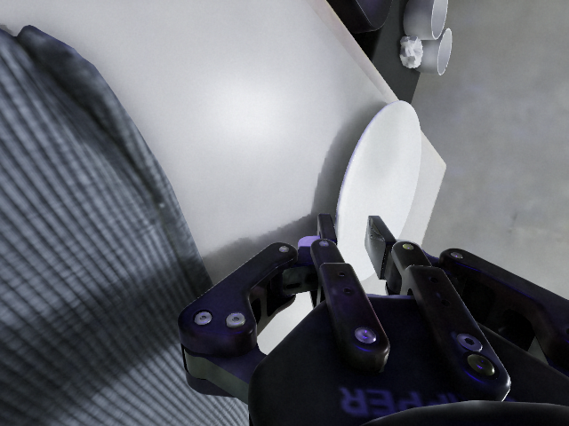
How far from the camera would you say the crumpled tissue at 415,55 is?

84 cm.

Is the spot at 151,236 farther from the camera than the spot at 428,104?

No.

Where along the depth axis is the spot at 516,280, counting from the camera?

10 cm.

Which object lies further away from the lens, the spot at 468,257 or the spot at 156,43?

The spot at 468,257.

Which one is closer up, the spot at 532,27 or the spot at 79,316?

The spot at 79,316.

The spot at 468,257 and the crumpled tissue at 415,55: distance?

95 cm.

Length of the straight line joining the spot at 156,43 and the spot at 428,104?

138 cm.

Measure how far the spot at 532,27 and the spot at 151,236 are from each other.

151 cm.

